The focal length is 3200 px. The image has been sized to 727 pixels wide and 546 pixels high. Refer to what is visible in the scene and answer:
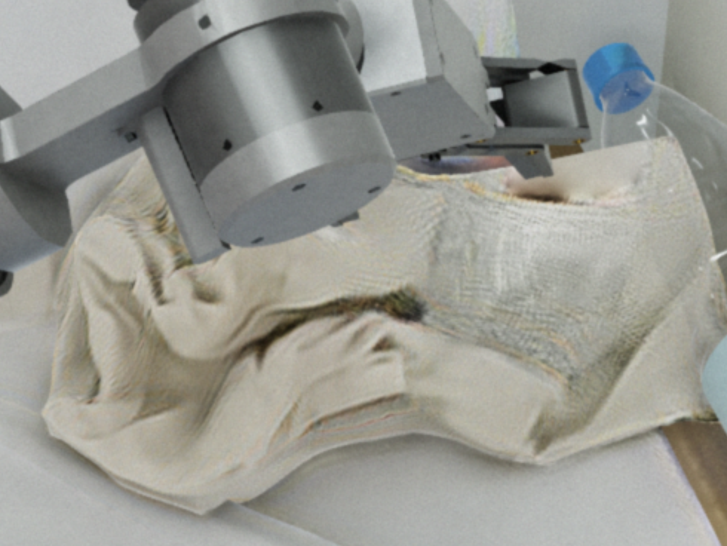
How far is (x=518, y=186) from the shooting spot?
1.538 meters

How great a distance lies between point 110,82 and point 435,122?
22.3 centimetres

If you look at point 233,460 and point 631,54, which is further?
point 631,54

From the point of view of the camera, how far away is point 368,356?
1449 millimetres

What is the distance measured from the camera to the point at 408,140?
120.4 centimetres

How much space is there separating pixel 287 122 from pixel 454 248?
539 mm

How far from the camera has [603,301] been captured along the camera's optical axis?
1.512m

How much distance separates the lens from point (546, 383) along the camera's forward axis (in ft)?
4.803

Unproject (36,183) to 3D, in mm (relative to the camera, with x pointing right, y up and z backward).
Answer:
(-105, 29, -1024)

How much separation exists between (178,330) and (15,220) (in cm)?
44.9

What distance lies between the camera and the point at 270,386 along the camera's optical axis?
143.7 centimetres

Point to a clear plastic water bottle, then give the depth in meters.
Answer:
(692, 189), 1.524 meters

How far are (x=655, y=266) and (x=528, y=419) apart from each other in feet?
0.374

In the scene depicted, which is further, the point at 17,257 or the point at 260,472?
the point at 260,472

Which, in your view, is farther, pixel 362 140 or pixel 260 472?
pixel 260 472

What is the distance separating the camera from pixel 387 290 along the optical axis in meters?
1.466

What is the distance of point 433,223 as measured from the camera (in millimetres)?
1496

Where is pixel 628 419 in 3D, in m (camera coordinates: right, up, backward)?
(0.122, -0.068, -1.478)
